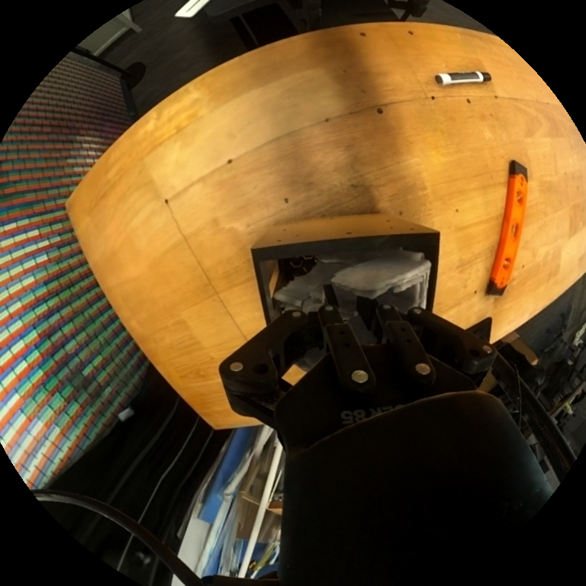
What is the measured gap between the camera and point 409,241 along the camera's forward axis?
0.441 ft

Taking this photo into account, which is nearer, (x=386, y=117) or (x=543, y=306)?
(x=386, y=117)

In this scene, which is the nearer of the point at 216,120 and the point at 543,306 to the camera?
the point at 216,120

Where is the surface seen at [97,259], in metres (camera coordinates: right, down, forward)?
(-0.343, -0.059, 0.289)

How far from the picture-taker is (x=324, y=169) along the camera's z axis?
0.236 m

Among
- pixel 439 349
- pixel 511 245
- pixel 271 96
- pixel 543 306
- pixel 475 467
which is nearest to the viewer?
pixel 475 467

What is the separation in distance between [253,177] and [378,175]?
0.149 m

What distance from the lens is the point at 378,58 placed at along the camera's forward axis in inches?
6.37

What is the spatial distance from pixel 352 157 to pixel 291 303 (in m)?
0.188

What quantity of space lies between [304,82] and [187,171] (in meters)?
0.185

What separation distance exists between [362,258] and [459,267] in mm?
227

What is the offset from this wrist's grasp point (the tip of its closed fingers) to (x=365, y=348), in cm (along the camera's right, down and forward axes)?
(-0.7, 2.3, -7.5)

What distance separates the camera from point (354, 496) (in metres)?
0.027

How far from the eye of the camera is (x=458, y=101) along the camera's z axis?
173 millimetres

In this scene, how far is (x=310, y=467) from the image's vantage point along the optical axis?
0.040 metres

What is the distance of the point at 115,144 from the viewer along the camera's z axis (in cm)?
21.2

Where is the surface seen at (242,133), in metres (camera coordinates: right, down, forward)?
(-0.060, -0.190, 0.219)

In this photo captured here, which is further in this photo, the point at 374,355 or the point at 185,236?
the point at 185,236

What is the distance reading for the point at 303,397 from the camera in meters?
0.073

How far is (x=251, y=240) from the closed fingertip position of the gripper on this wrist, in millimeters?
154

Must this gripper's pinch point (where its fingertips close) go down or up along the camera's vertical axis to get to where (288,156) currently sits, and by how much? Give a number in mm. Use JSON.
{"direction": "up", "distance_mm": 161}

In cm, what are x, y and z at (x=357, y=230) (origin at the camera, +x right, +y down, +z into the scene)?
(4.7, -4.5, 15.5)

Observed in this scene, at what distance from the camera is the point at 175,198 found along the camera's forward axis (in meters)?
0.253

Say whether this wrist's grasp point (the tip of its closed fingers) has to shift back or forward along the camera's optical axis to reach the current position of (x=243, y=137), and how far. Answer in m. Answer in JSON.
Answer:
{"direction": "forward", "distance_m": 0.051}

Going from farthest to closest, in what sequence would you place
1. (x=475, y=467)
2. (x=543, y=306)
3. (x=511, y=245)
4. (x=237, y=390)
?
1. (x=543, y=306)
2. (x=511, y=245)
3. (x=237, y=390)
4. (x=475, y=467)

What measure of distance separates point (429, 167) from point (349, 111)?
12.3cm

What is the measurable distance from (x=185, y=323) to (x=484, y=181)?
0.512 metres
